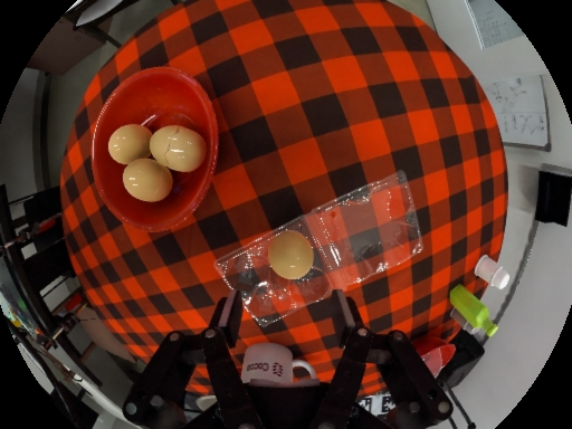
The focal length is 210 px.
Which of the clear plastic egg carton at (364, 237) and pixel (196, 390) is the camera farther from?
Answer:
pixel (196, 390)
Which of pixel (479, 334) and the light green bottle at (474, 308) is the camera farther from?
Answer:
pixel (479, 334)
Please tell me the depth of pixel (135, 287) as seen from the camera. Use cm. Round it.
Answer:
about 26 centimetres
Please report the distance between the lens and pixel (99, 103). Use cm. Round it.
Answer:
about 18 centimetres
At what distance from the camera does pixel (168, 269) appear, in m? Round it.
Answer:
about 0.25 metres
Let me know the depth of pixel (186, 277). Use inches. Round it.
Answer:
about 10 inches
